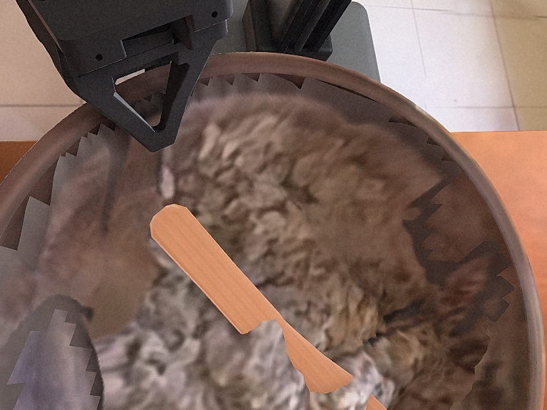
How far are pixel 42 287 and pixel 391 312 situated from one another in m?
0.222

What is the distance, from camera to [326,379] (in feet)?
0.951

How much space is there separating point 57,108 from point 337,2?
2.161 feet

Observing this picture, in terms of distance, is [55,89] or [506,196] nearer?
[506,196]

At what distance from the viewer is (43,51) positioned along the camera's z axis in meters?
1.131

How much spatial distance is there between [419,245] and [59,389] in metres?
0.240

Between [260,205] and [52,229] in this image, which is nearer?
[52,229]

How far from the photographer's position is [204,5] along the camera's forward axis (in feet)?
0.589

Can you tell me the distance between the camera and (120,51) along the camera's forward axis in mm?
173

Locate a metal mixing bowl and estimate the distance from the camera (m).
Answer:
(471, 217), 0.307 m

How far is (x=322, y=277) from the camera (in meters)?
0.311

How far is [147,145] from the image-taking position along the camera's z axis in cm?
26.1

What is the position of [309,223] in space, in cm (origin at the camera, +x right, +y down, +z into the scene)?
(2.3, 1.2, 31.6)

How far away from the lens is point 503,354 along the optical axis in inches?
11.80

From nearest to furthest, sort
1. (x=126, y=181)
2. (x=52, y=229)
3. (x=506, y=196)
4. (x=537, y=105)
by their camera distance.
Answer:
(x=52, y=229) → (x=126, y=181) → (x=506, y=196) → (x=537, y=105)

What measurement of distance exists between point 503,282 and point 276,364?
146mm

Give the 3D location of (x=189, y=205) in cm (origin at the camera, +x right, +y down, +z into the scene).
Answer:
(-5.2, 0.0, 31.1)

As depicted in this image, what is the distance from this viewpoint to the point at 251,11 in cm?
97.0

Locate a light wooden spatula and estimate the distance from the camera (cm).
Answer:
(185,248), 28.0 cm
